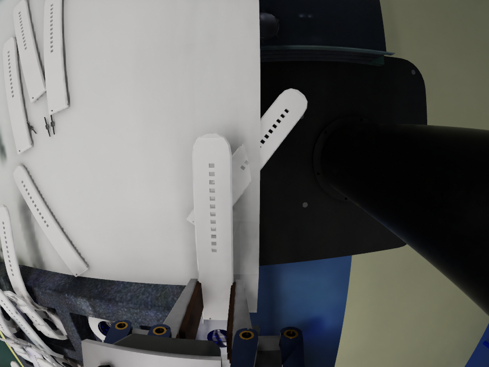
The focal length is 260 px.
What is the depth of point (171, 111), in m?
0.167
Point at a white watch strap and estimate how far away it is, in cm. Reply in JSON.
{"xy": [212, 286], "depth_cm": 15.4}
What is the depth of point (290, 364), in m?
0.078
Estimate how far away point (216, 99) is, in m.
0.163
